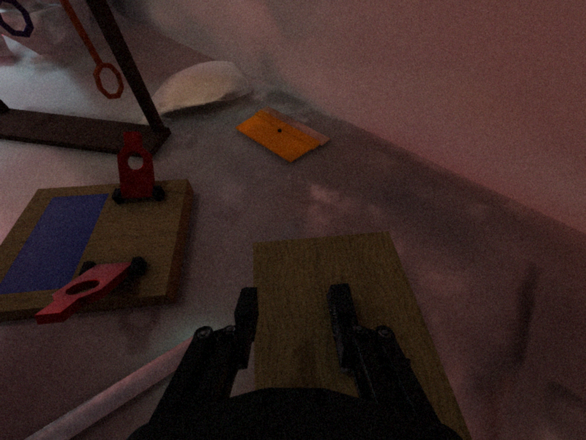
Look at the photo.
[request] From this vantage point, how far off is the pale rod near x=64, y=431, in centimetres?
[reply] 23.2
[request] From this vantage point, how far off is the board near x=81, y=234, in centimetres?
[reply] 34.3
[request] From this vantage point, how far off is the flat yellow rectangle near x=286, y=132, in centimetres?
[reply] 54.1
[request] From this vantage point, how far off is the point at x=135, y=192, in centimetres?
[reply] 37.1
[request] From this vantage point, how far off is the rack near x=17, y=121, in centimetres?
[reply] 53.1
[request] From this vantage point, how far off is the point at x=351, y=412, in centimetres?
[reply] 7.0
